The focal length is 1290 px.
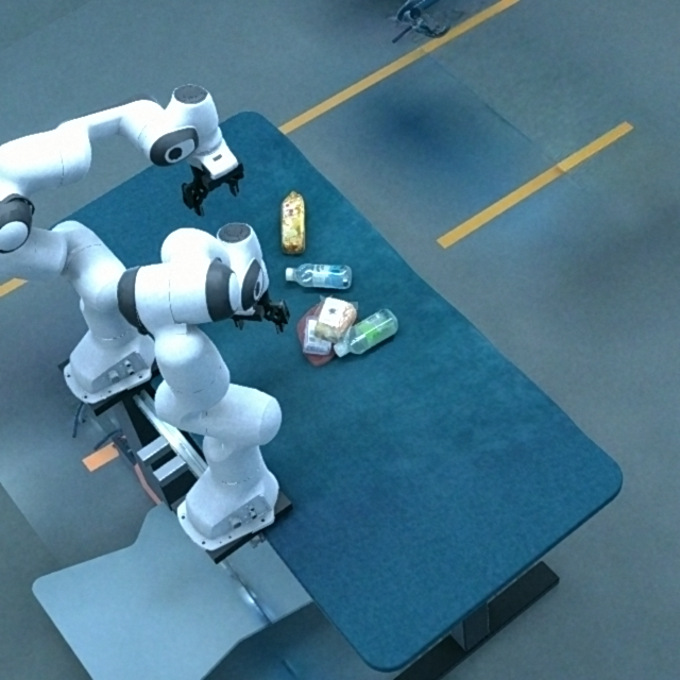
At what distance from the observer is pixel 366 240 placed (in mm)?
3206

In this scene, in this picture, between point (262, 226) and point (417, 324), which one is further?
point (262, 226)

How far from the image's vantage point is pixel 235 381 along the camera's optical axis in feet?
9.823

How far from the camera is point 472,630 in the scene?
319.6cm

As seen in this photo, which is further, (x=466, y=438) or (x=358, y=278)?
(x=358, y=278)

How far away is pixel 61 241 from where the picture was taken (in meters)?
2.665

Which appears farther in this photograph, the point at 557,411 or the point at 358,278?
the point at 358,278

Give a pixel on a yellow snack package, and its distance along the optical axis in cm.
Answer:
(292, 218), 323.5 cm

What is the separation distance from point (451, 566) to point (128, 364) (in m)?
0.875

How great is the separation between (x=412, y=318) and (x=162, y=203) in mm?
772

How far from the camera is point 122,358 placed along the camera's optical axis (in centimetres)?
294.6

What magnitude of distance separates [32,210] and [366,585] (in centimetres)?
100.7

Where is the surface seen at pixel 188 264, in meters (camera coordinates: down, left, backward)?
(-0.133, 0.265, -2.259)

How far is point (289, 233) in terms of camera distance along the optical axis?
3.207 metres

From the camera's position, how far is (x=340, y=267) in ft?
10.151

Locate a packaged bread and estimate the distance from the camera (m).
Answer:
(329, 327), 2.949 m

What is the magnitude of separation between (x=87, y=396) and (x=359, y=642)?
2.892 feet

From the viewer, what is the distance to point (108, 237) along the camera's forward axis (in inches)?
130.33

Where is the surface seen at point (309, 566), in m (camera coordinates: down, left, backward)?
(0.473, 0.063, -2.690)
